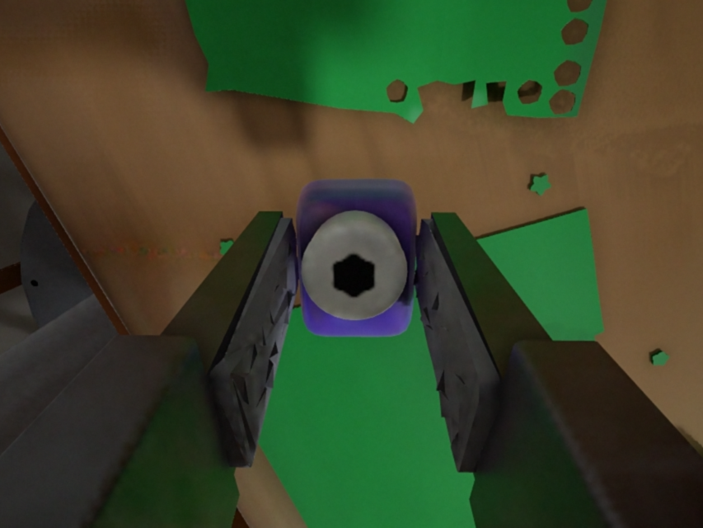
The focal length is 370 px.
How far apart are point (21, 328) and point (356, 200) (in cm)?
139.0

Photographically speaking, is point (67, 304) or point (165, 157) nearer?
point (165, 157)

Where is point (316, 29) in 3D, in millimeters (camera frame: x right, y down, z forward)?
(-11, -75, 118)

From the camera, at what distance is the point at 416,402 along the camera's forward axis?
0.17 meters

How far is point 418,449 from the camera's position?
0.569 feet

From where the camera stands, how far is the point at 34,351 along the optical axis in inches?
13.31

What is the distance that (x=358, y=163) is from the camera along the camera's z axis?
133 mm

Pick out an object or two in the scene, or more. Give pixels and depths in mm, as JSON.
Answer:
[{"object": "purple craft punch", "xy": [361, 244], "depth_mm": 52}]

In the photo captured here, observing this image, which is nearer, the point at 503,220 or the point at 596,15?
the point at 596,15

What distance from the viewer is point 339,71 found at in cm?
12.2

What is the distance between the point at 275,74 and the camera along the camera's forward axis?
0.403 ft

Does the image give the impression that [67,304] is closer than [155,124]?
No

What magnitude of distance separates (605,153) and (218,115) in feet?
0.45

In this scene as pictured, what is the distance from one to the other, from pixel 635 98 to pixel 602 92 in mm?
12

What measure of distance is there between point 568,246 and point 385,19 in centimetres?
10.2

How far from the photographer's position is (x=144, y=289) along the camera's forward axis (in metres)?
0.15

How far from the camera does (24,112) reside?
131 mm

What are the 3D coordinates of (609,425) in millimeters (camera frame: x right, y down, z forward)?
(17, 11, 24)
